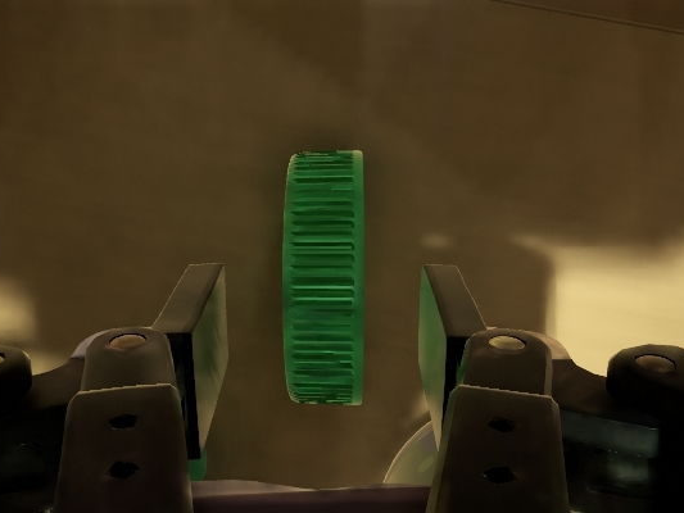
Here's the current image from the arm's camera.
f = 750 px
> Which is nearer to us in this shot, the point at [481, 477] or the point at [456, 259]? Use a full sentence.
In this photo, of the point at [481, 477] and the point at [456, 259], the one closer to the camera is the point at [481, 477].
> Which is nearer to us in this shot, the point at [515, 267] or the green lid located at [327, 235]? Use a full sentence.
In this photo, of the point at [515, 267] and the green lid located at [327, 235], the one closer to the camera is the green lid located at [327, 235].
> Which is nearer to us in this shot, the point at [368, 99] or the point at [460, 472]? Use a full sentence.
In this photo, of the point at [368, 99] and the point at [460, 472], the one closer to the camera is the point at [460, 472].
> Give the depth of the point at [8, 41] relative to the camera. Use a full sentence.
The distance from the camera to the point at [8, 41] is 19.4 centimetres.
